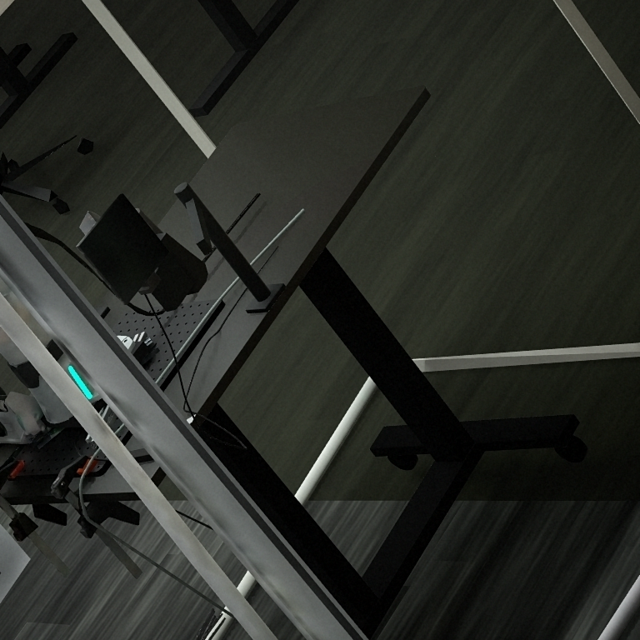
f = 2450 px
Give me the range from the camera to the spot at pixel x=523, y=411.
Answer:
approx. 5.59 metres
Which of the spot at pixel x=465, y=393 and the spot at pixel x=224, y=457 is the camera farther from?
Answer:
the spot at pixel x=465, y=393
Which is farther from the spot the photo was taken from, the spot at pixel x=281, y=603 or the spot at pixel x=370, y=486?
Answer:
the spot at pixel x=370, y=486
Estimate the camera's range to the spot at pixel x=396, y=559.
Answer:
approx. 5.21 metres
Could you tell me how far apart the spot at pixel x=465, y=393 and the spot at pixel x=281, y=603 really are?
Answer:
approx. 2.05 metres
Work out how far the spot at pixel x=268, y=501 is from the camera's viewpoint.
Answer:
approx. 4.95 metres
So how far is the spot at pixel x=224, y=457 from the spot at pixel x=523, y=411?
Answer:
approx. 0.95 metres
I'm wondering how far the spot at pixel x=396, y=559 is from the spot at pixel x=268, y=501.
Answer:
approx. 0.40 metres
